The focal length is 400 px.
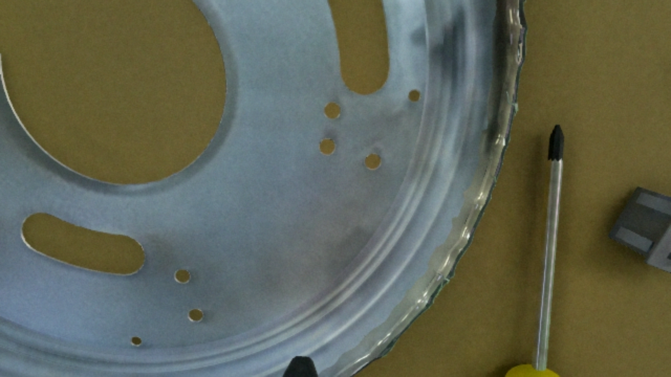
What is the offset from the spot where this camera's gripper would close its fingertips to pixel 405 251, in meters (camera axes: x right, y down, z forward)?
(0.032, -0.026, 0.034)

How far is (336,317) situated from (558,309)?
3.56 inches

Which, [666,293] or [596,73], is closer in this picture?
[596,73]

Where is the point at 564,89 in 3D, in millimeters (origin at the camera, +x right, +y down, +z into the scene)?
(79, -34, 138)

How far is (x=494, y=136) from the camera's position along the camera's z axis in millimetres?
110

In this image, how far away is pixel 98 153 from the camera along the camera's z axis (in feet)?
0.46

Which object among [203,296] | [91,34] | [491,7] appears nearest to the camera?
[491,7]

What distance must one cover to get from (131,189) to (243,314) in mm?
63

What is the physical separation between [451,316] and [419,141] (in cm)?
7.3

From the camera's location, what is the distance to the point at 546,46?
134 millimetres

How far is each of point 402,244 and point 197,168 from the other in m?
0.08

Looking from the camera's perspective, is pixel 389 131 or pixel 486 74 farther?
pixel 389 131

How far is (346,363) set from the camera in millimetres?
127

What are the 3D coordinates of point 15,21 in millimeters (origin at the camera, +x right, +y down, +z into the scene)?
(-102, -53, 127)

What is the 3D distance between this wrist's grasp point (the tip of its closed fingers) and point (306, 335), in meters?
0.05

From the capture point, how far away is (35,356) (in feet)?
0.50

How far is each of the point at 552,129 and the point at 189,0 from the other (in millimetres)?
130

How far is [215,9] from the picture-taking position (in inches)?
5.00

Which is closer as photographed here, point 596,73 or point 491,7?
point 491,7

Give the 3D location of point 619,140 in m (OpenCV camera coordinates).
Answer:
(0.102, -0.017, 0.143)

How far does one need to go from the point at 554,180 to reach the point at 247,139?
0.11 m

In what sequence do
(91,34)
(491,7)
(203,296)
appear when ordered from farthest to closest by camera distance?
(203,296)
(91,34)
(491,7)

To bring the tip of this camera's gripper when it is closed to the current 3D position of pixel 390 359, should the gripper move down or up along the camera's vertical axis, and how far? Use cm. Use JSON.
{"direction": "down", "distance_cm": 2.2}

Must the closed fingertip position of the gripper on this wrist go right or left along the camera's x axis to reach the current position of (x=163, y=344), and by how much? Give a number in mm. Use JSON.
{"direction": "left", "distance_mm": 60}

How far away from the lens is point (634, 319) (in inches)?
6.40

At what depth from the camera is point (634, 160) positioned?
145 millimetres

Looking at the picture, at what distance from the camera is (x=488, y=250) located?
0.15 metres
